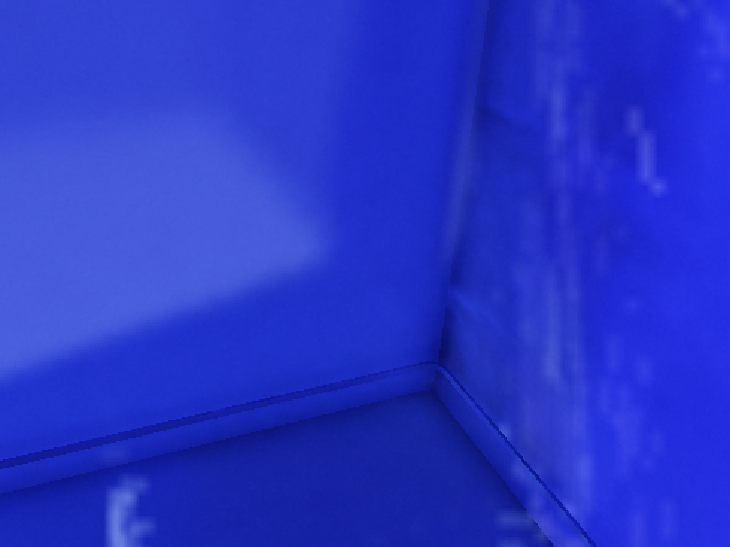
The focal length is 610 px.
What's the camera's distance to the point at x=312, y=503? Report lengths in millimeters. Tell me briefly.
Depth: 158mm.
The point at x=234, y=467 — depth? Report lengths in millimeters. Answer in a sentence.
The depth is 166mm.
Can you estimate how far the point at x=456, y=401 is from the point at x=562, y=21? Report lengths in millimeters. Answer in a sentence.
That's roughly 109mm.
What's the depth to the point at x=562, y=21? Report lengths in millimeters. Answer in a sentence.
Its depth is about 129mm.
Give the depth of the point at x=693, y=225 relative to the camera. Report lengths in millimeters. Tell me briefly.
111mm.
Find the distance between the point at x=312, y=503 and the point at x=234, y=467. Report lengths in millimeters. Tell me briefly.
approx 25mm
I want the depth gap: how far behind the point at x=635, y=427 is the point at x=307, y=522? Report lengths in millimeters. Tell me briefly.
23mm.
